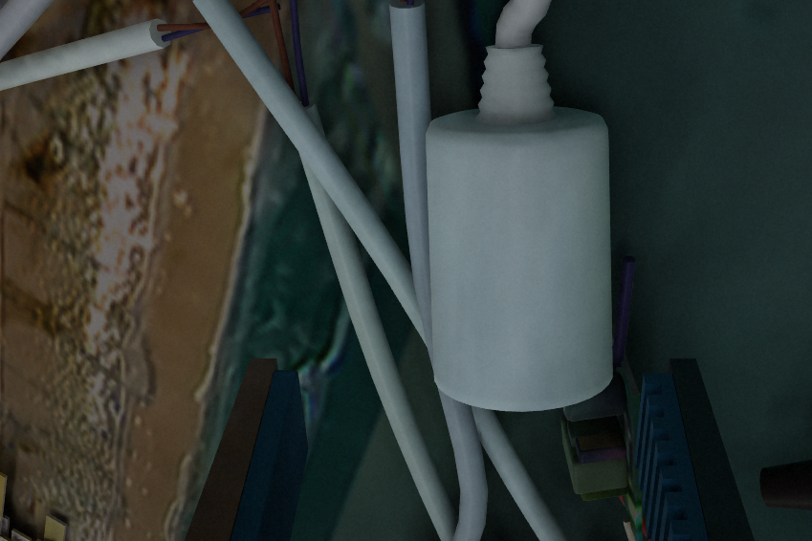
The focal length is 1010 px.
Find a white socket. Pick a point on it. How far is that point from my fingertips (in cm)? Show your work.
Where the fingertips would meet: pixel (473, 409), depth: about 14.1 cm
White socket: pixel (492, 332), depth: about 14.3 cm
Ahead = object depth - fingertip depth = 14.3 - 14.1 = 0.2 cm
Right of the fingertips: about 0.3 cm
Down from the fingertips: about -1.0 cm
Straight-line distance = sqrt(ahead^2 + right^2 + down^2) = sqrt(0.2^2 + 0.3^2 + (-1.0)^2) = 1.1 cm
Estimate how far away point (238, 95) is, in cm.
18.5
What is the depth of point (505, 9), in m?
0.144
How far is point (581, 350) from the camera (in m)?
0.146
